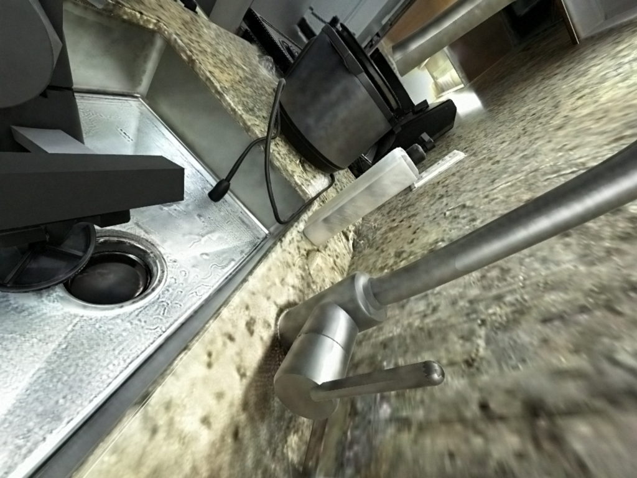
Operator: dist the faucet located at (320, 358) to the point at (295, 294), in centimetres? Round it. Spell it out.
Robot: Thirteen centimetres
Operator: Does the faucet located at (320, 358) lie beyond 20 centimetres of the camera? (yes/no)
Robot: No
Operator: Does the black kitchen appliance located at (339, 84) or the point at (76, 350) sit farther from the camera?
Robot: The black kitchen appliance located at (339, 84)
Operator: how far is the point at (332, 45) from the black kitchen appliance located at (339, 84) in real life
[centimetres] Round it. Spell it out.
Robot: Six centimetres
Operator: camera to the point at (332, 45) distance pls
[centimetres] Round it. Spell it out.
Robot: Thirty-six centimetres
Operator: How far apart, point to point, are the point at (46, 99) and the white soap bottle located at (366, 194), in centimetres? Round it. Spell it out.
Robot: Twenty-eight centimetres
Operator: Relative to the camera, is the point at (65, 198) farther off than the white soap bottle located at (366, 194)? (yes/no)
Robot: No
Operator: Distance of the point at (46, 99) from the lens, in centimetres? Round it. Spell it out.
Robot: Thirteen centimetres
